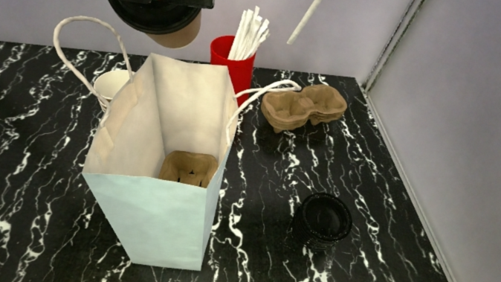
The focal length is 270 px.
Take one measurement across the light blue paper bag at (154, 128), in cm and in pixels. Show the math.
Actual size ≈ 25.9 cm
Opposite edges: (119, 241), (177, 59)
Size in pixels = √((177 − 119)² + (241 − 59)²) = 191 px
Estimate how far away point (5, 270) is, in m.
0.419
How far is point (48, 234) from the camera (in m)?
0.461
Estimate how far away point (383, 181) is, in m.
0.639
